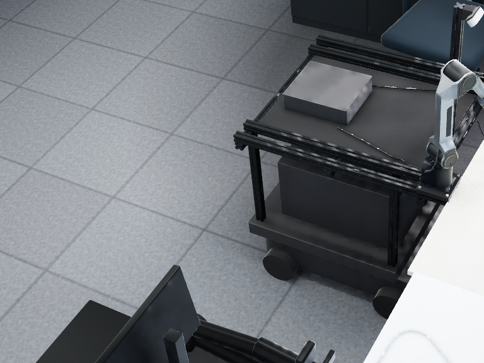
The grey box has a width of 0.3 m.
